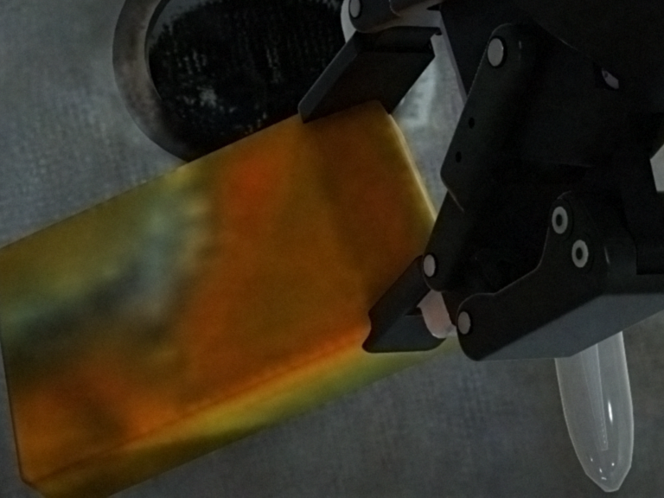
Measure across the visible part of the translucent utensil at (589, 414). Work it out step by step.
Physical size ~ 2.0 cm
Opposite edges: (565, 418), (632, 409)
Size in pixels = sqrt((632 - 565)**2 + (418 - 409)**2) = 68 px
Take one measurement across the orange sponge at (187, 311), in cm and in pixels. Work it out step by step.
Physical size ~ 11.6 cm
Opposite edges: (7, 389), (433, 206)
Size in pixels = sqrt((433 - 7)**2 + (389 - 206)**2) = 464 px
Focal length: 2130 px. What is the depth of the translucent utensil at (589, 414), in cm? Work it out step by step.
Distance = focal length * physical size / size in pixels = 2130 * 2.0 / 68 = 62.6 cm
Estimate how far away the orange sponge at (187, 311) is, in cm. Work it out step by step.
Distance = focal length * physical size / size in pixels = 2130 * 11.6 / 464 = 53.2 cm
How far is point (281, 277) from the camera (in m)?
0.520
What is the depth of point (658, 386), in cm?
64.0
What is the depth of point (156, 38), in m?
0.729
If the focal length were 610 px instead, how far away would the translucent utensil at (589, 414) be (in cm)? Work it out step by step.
Distance = focal length * physical size / size in pixels = 610 * 2.0 / 68 = 17.9 cm
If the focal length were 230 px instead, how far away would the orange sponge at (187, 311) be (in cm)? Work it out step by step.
Distance = focal length * physical size / size in pixels = 230 * 11.6 / 464 = 5.8 cm
